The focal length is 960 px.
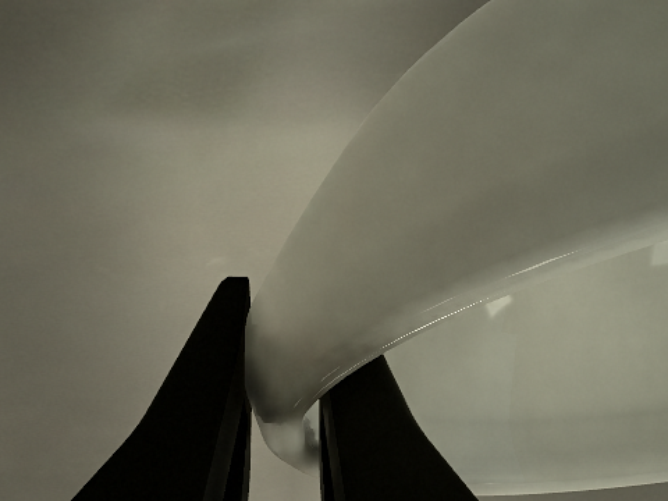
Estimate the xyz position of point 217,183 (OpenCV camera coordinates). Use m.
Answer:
(-0.034, -0.020, 0.284)

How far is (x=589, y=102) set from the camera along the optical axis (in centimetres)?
6.7

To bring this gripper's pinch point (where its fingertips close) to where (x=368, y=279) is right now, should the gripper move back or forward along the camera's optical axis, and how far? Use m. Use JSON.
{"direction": "back", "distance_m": 0.045}

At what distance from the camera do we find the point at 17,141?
0.25 meters

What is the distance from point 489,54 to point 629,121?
0.76 inches

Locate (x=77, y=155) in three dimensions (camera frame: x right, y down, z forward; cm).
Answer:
(-7.0, -2.6, 25.9)

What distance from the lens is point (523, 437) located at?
0.539ft

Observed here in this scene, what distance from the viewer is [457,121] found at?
0.248ft

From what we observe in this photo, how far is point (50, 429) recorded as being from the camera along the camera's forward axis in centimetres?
47.6

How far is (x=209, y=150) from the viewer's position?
0.877 feet

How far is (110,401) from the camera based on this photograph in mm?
450

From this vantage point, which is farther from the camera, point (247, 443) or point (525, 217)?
point (247, 443)

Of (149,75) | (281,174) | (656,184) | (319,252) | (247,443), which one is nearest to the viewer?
(656,184)

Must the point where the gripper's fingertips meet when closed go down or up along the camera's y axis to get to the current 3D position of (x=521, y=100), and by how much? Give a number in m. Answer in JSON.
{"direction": "up", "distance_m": 0.019}

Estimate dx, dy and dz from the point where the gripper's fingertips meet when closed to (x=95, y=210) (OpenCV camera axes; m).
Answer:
(-0.066, -0.020, 0.164)

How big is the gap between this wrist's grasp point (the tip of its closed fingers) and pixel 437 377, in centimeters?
4.2

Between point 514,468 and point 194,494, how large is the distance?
0.09m

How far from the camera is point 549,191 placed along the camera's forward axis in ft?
0.22

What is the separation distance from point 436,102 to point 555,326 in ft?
0.30

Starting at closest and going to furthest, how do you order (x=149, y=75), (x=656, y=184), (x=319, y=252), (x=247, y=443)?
(x=656, y=184), (x=319, y=252), (x=247, y=443), (x=149, y=75)

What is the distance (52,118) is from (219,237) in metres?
0.09

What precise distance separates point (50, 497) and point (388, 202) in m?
0.58

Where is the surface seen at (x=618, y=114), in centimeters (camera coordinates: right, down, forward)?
(1.9, -0.9, 6.6)

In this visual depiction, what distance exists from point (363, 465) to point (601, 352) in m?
0.10

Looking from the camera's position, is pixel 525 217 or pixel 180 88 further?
pixel 180 88

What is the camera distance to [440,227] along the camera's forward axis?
0.07 metres

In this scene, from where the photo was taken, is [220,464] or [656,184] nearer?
[656,184]
